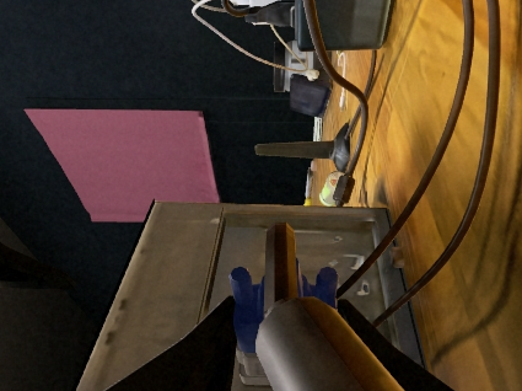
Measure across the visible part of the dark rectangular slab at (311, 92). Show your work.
True size ~ 7.9 cm
Edges: (290, 86), (330, 97)
Size in the image = sqrt((330 - 290)**2 + (97 - 86)**2) = 41 px
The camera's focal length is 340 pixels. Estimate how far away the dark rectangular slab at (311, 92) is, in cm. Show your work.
Depth = focal length * true size / size in the image = 340 * 7.9 / 41 = 65.5 cm
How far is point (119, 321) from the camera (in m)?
0.197
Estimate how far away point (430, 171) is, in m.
0.112
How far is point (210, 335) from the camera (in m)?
0.083
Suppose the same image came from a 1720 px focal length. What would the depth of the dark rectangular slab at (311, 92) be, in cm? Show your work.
Depth = focal length * true size / size in the image = 1720 * 7.9 / 41 = 331.4 cm
